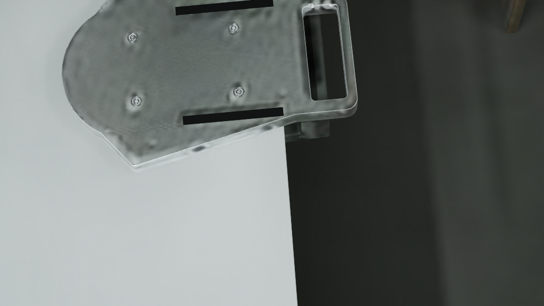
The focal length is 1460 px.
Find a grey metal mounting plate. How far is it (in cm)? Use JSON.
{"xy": [260, 76], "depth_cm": 138.6}
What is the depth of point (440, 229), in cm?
203.0
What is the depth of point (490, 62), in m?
2.114
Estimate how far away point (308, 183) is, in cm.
206.1
